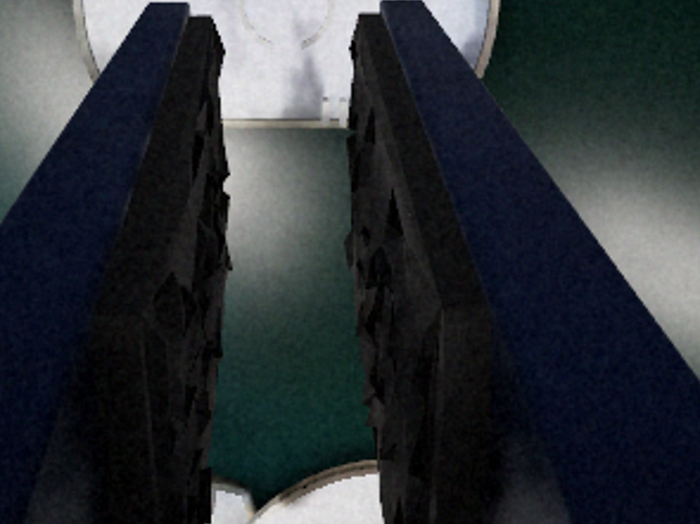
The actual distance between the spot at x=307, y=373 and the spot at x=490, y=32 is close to 0.085 m.
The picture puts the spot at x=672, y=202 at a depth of 0.219 m.
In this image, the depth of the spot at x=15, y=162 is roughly 0.207 m.
